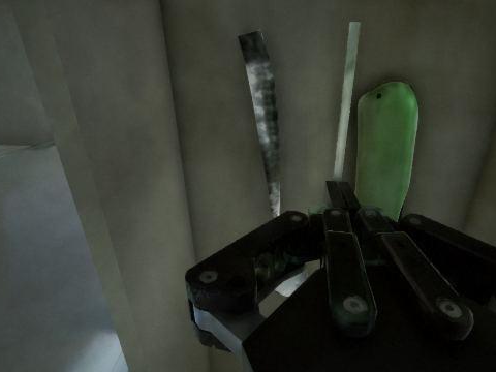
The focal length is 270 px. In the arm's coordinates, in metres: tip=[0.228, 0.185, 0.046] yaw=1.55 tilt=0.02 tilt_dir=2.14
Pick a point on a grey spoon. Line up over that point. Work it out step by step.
Grey spoon: pixel (248, 45)
Going straight down, the gripper lands at: (324, 171)
Offset right in the image ≈ -0.055 m
Offset up in the image ≈ 0.085 m
Image right, in the arm's axes = (cos(yaw), sin(yaw)) = (cos(1.55), sin(1.55)) = (0.021, 1.000)
Image up, in the arm's axes = (-sin(yaw), cos(yaw)) = (-1.000, 0.021)
Move = offset right × image right + offset up × image up = -0.055 × (0.021, 1.000) + 0.085 × (-1.000, 0.021) = (-0.086, -0.053) m
New position = tip + move = (0.228, 0.185) + (-0.086, -0.053) = (0.142, 0.132) m
Length of the move = √((-0.086)² + (-0.053)²) = 0.101 m
Lined up before moving (within 0.02 m)? 0.101 ≥ 0.02, so no
